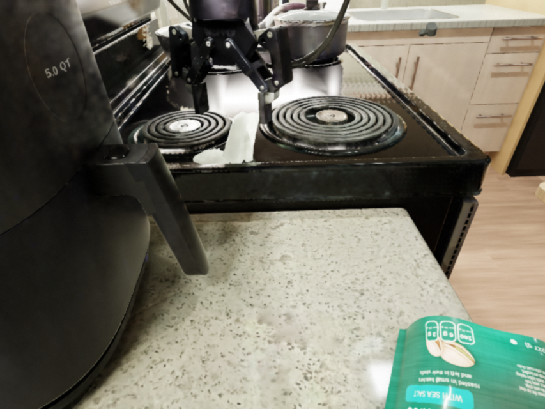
Work out whether the drawer seen at <505, 39> or the white scrap seen at <245, 137> is the more distant one.
=> That would be the drawer.
Which one is farther, camera-wise: the spot at <416, 337> or the spot at <21, 211>?
=> The spot at <416, 337> is deeper.
the depth at the spot at <10, 71>?
=> 0.176 m or so.
